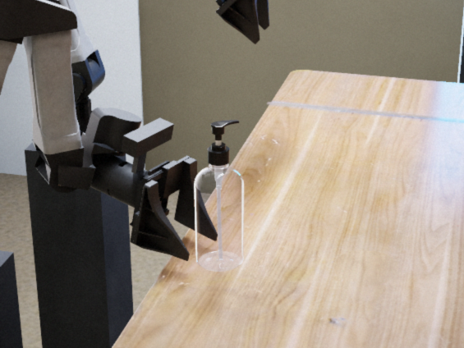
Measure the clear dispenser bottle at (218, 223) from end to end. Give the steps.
Real size ≈ 15.5 cm
Edge pixels: (218, 165), (218, 271)
Apparent size = 271 - 165 = 106 px
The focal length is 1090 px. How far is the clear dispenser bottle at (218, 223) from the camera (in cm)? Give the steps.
Distance from the camera = focal length * real size / apparent size = 1090 * 15.5 / 106 = 159.4 cm
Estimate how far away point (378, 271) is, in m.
1.562
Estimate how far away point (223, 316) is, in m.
1.448
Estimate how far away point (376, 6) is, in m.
3.414
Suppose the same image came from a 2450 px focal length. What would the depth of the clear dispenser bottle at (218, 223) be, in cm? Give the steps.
Distance from the camera = focal length * real size / apparent size = 2450 * 15.5 / 106 = 358.3 cm
